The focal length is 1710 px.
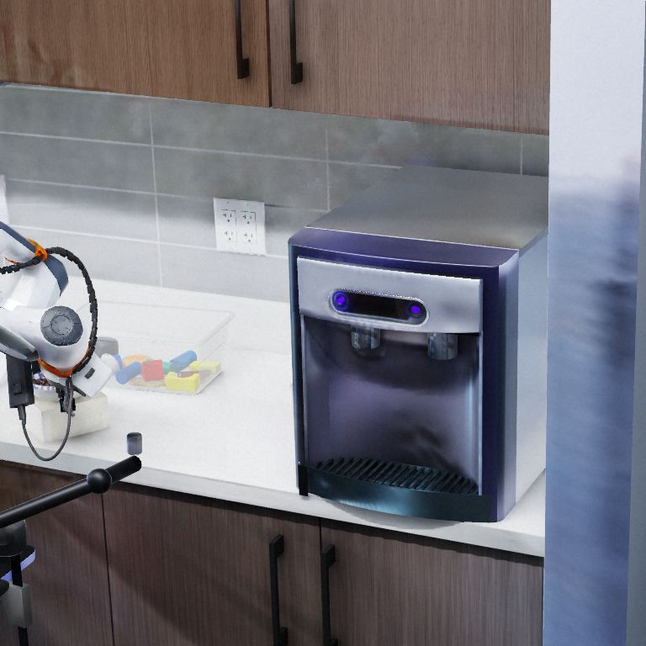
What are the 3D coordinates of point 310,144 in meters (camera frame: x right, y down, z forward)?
(-0.024, -0.353, 3.371)

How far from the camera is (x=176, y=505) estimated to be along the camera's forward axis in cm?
303.7

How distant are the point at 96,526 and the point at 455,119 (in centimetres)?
100.0

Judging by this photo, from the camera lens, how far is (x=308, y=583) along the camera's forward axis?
2966 millimetres

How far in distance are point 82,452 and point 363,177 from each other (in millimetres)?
774

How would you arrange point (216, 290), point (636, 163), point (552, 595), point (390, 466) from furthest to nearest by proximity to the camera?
point (216, 290) → point (390, 466) → point (552, 595) → point (636, 163)

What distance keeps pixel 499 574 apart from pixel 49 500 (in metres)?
0.752

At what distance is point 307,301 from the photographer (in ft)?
9.071

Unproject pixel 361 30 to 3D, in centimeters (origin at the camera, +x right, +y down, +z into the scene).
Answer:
(6.4, -49.0, 286.5)

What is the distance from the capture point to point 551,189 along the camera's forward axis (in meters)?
2.478

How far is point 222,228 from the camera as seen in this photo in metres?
3.515

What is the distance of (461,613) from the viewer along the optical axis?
2849 mm

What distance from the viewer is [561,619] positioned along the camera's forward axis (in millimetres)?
2704

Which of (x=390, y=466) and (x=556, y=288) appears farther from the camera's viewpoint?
(x=390, y=466)

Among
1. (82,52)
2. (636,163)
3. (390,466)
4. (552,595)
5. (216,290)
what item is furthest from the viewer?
(216,290)

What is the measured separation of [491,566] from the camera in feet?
9.170

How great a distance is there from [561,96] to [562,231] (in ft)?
0.657

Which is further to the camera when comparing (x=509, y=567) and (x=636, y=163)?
(x=509, y=567)

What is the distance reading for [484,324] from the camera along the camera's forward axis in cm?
265.5

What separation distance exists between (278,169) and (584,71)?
1120 millimetres

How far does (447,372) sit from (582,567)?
38.3cm

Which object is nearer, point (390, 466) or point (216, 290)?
point (390, 466)

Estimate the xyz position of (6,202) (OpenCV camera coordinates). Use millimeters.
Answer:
(-693, -264, 3737)
